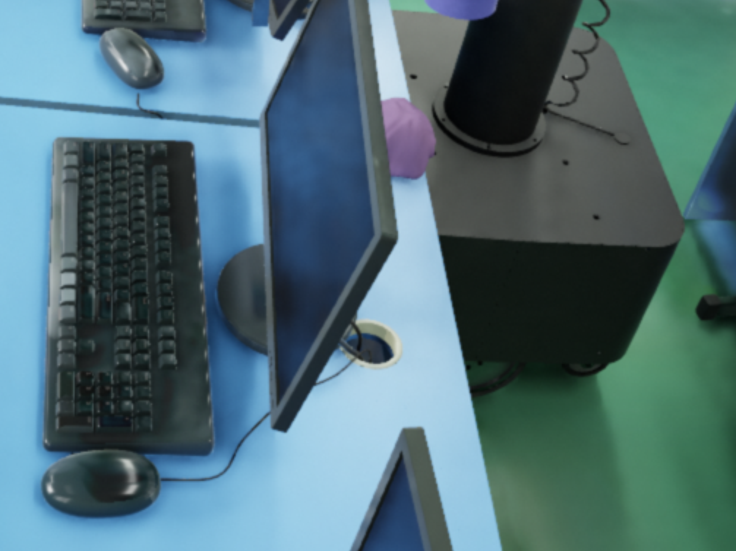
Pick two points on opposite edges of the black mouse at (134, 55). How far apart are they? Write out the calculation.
Actual span ≈ 5.6 cm
Edges: (114, 74), (147, 45)
Span in the image = √((147 − 114)² + (74 − 45)²) = 44 px
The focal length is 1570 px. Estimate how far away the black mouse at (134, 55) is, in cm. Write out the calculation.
Distance from the camera = focal length × actual span ÷ span in the image = 1570 × 5.6 ÷ 44 = 199.8 cm
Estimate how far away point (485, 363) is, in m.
2.627
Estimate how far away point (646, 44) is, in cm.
363.6
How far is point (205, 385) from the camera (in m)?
1.592
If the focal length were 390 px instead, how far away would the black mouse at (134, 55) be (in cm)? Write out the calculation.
Distance from the camera = focal length × actual span ÷ span in the image = 390 × 5.6 ÷ 44 = 49.6 cm
